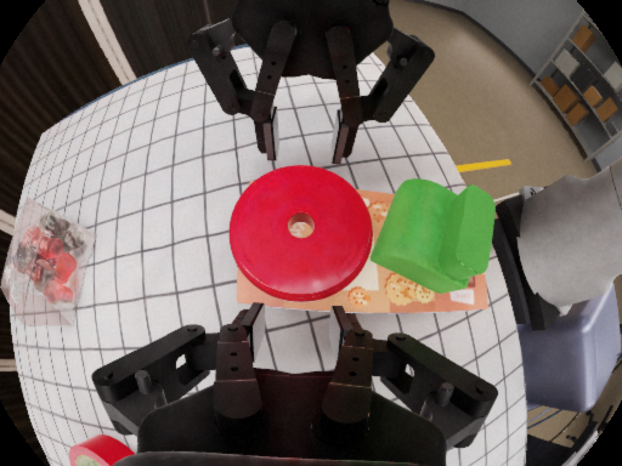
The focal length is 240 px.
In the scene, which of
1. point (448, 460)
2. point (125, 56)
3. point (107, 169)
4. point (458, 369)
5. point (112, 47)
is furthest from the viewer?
point (125, 56)

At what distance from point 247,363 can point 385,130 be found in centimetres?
28.4

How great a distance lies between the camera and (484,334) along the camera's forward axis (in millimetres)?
196

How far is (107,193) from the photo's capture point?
0.22 metres

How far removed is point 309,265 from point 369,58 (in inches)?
14.63

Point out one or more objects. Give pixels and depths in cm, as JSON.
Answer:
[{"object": "red round disc", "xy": [328, 254], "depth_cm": 15.2}, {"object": "green toy block", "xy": [457, 250], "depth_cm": 11.8}]

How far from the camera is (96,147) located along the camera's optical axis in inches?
9.72

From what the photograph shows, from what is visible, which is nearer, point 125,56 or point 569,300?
point 569,300

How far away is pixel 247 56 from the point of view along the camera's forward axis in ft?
1.03

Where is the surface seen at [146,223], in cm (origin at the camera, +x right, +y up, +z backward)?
(-17.3, 1.0, -21.5)

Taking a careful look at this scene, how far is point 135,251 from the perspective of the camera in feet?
0.67

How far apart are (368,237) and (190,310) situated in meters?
0.16

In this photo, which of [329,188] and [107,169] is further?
[107,169]

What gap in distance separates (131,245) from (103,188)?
104 mm

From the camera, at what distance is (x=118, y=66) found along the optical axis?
476mm

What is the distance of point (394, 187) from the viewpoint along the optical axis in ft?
0.80

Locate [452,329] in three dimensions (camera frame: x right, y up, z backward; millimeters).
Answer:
(139, -95, -198)

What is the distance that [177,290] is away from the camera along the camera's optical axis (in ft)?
0.65
